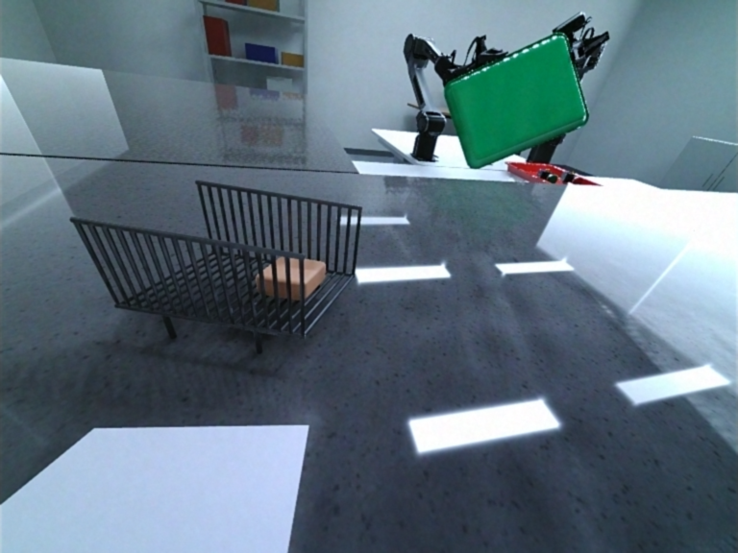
Operator: How far does the camera sit from the spot at pixel (508,266), in centimetres? Reply in plain English.
Robot: About 33.2 cm from the camera.
Operator: Camera-to-green tray @ (531,79) range, in centimetres? Reply in plain English.
Robot: Roughly 74.1 cm from the viewpoint.
Operator: What's the depth to the wire rack @ (118,228), in centimetres? Reply in plain English.
Robot: Maybe 14.8 cm.
Operator: Need depth of the spot at pixel (233,258) from the camera. [centimetres] Reply in plain English.
Robot: Roughly 15.2 cm from the viewpoint.
Operator: Which sits closer to the camera, the spot at pixel (439,167) or the spot at pixel (41,498), in this frame? Reply in plain English.
Robot: Should be the spot at pixel (41,498).
Operator: Estimate the camera's range to the spot at pixel (161,470). [centimetres] Reply in plain English.
Robot: Roughly 13.2 cm.
